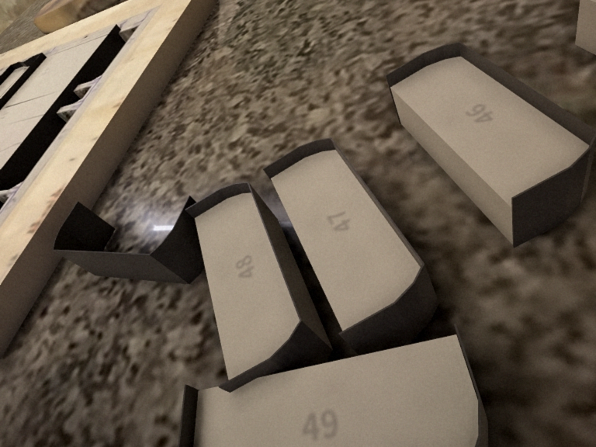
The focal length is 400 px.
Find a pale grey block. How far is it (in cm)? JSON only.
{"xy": [378, 306], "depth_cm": 9.9}
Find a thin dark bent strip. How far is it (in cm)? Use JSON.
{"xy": [174, 254], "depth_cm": 14.4}
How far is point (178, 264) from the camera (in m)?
0.147
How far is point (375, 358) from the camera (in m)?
0.092
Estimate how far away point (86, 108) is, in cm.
25.7
